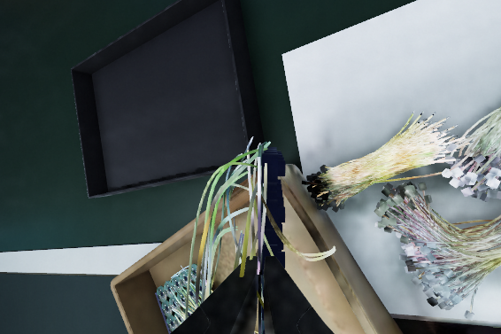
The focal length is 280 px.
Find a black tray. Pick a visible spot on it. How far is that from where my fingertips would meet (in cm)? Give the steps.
Where the fingertips would meet: at (260, 269), depth ≈ 10.7 cm
Black tray: at (152, 104), depth ≈ 36.7 cm
Forward = object depth - fingertip depth = 36.7 - 10.7 = 26.0 cm
Right of the fingertips ≈ -15.4 cm
Down from the fingertips ≈ -11.3 cm
Total distance = √(forward² + right² + down²) = √(26.0² + (-15.4)² + (-11.3)²) = 32.3 cm
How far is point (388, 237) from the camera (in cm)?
23.7
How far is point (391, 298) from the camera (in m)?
0.237
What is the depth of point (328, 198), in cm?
23.5
